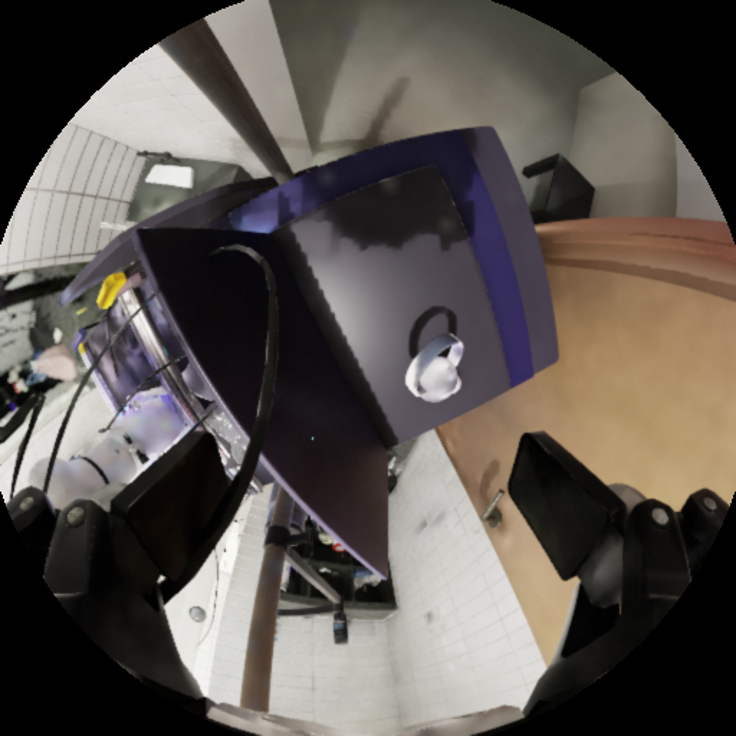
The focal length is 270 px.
The spot at pixel [91, 408] and the spot at pixel [548, 329]: which of them is farther from the lens?
The spot at pixel [91, 408]
Guess how far the spot at pixel [158, 171] is from the lens.
62.5 centimeters
what depth is the spot at pixel [534, 263] at
47.4 centimeters
Work out how far the spot at pixel [207, 131] is from the camera's viewpoint.
42.6 centimeters
